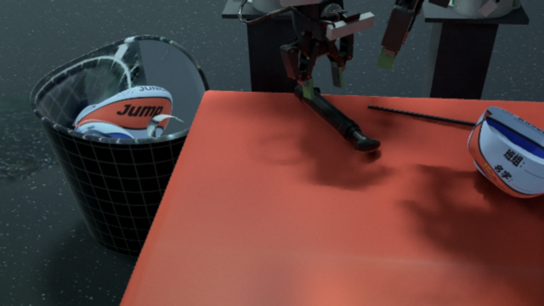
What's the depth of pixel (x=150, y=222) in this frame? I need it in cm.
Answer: 123.1cm
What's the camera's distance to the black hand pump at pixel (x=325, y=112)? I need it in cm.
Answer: 96.9cm
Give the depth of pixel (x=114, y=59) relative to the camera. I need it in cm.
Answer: 132.3cm
